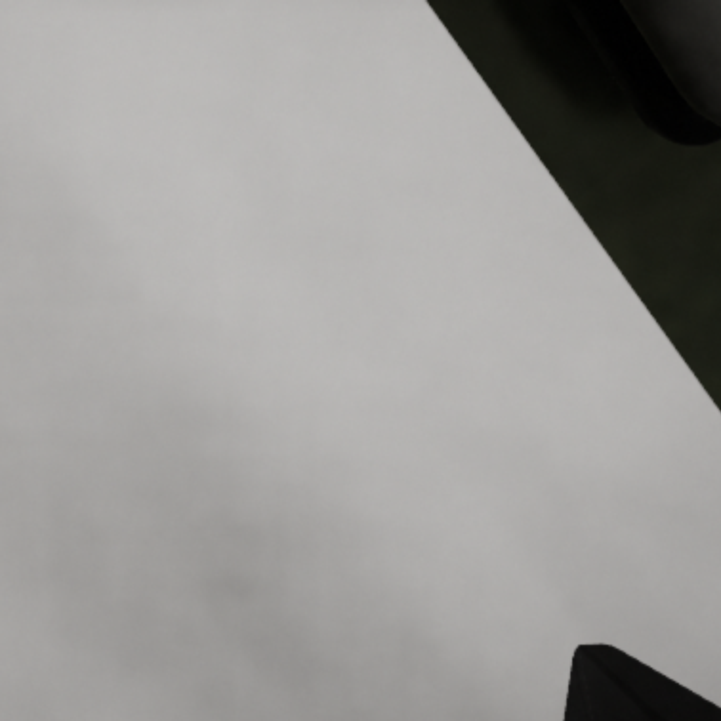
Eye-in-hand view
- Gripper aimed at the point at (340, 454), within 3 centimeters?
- no
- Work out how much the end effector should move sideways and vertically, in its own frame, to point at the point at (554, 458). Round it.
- 6 centimeters right and 3 centimeters down
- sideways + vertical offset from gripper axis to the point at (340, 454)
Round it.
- 2 centimeters right and 3 centimeters down
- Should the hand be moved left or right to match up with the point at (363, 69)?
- right
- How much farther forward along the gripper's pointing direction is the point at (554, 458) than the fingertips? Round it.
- 10 centimeters
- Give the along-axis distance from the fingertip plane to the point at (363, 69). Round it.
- 11 centimeters
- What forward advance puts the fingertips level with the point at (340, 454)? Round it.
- 10 centimeters
